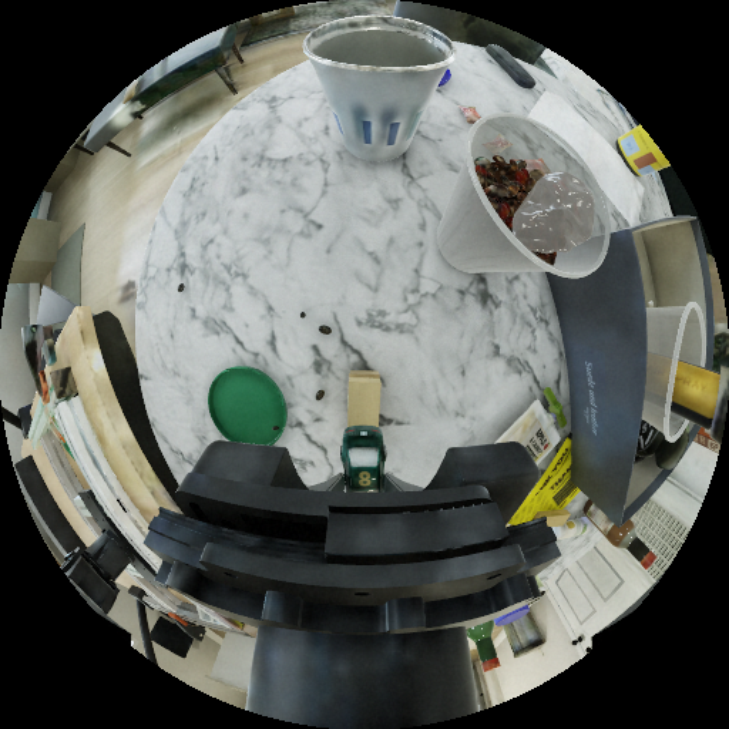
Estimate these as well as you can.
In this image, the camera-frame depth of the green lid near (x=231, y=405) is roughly 225 millimetres.
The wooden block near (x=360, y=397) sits 194 millimetres from the camera.
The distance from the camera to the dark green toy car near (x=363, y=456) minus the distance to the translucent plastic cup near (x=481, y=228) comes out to 34 millimetres.
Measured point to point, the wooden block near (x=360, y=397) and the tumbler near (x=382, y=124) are 211 millimetres apart.
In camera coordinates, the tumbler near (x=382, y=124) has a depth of 122 millimetres.
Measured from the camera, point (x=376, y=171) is 186 millimetres away.
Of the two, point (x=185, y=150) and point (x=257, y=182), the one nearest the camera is point (x=257, y=182).
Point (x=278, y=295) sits 209 millimetres from the camera.
